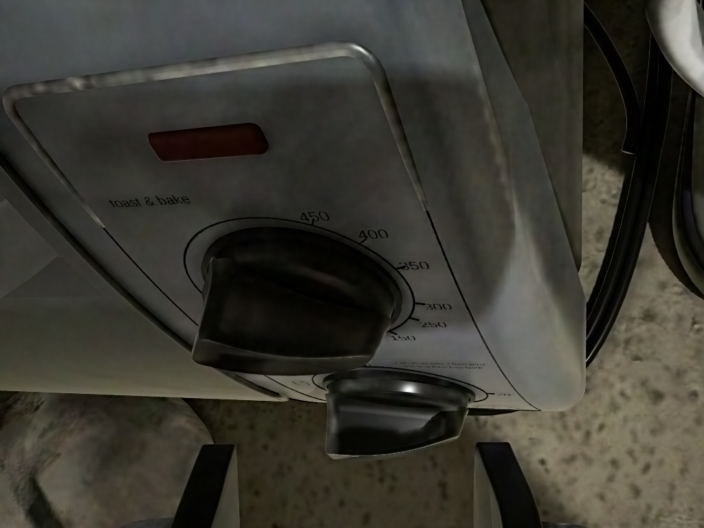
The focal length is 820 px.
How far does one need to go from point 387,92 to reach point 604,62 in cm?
21.2

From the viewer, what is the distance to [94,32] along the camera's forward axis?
116mm

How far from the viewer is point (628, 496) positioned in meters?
0.250

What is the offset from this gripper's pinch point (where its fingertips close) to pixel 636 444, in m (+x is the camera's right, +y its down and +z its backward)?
(0.087, 0.009, -0.074)

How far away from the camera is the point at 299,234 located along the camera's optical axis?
0.140 m

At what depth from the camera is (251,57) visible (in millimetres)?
112

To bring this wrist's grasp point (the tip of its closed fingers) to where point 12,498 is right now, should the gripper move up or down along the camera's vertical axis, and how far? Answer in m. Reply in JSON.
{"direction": "down", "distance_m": 0.036}

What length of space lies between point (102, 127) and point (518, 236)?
0.072 m

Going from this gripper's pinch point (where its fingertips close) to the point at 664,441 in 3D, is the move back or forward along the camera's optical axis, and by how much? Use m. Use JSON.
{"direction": "forward", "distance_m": 0.071}

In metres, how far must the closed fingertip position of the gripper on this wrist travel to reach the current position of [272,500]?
0.121

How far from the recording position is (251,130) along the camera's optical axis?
0.122 m

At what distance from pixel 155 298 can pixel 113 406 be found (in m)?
0.146

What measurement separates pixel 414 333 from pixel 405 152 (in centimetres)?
5.6

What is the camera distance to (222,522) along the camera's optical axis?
6.05 inches

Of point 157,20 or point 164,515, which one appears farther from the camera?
point 164,515

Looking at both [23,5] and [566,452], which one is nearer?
[23,5]

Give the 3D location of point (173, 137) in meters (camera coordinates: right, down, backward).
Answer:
(-0.028, -0.020, -0.127)

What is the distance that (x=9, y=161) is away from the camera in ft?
0.465

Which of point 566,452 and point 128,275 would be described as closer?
point 128,275

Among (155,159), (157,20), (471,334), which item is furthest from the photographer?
(471,334)

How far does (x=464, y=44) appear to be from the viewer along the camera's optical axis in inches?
4.34

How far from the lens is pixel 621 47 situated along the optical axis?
0.974 ft

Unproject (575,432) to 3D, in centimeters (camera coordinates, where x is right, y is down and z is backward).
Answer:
(7.1, 5.4, -26.2)

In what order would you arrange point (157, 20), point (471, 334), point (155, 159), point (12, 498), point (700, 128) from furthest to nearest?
1. point (12, 498)
2. point (700, 128)
3. point (471, 334)
4. point (155, 159)
5. point (157, 20)

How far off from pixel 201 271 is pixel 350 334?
0.103ft

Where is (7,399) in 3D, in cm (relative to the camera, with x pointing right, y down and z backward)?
(-14.7, 5.7, -34.9)

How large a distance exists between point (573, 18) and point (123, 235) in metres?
0.164
